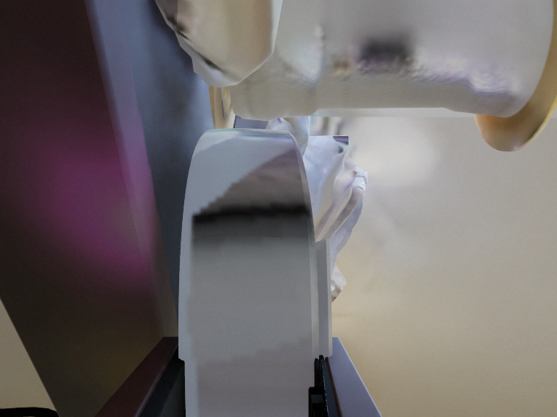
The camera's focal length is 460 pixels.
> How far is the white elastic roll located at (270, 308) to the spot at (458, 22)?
Approx. 18.4cm
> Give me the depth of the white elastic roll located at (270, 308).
Approx. 9.3cm
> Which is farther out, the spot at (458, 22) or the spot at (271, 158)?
The spot at (458, 22)
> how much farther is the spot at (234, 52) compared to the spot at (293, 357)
Approx. 4.1cm
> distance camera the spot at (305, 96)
Approx. 23.6cm
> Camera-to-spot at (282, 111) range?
Approx. 24.7cm
